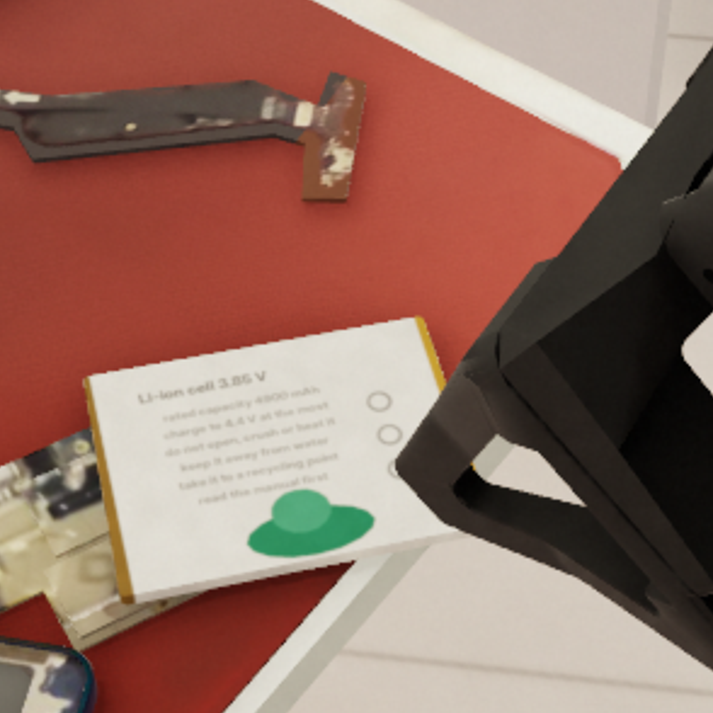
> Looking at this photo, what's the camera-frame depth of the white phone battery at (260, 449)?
49.0 centimetres
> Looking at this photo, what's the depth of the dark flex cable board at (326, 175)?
54.7 centimetres
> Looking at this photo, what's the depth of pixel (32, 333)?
52.2 centimetres
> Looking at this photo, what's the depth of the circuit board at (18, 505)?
48.8 centimetres
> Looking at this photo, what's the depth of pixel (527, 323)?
26.7 centimetres
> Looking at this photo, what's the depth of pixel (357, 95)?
56.4 centimetres
